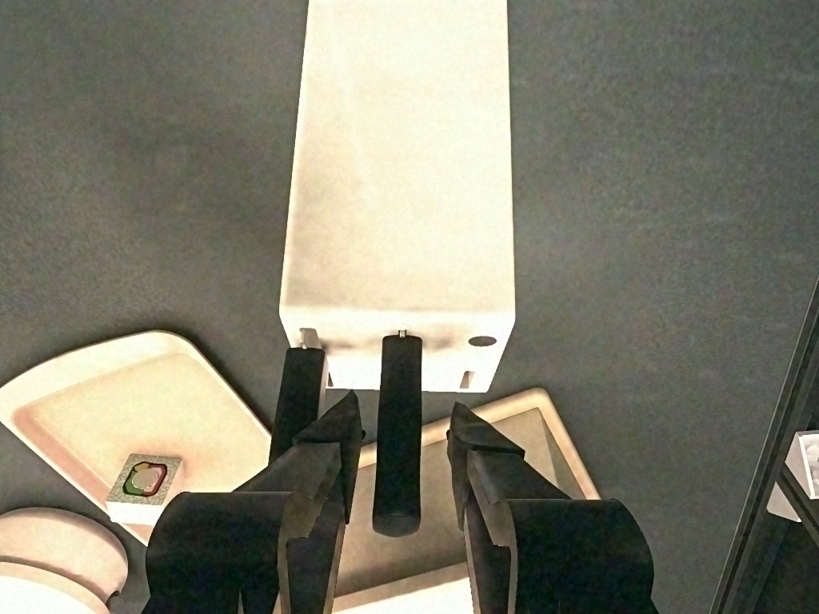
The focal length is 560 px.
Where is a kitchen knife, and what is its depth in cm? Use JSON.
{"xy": [404, 380], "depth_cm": 15.3}
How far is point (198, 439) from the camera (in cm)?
37.1
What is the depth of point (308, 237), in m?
0.161
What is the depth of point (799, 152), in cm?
26.1
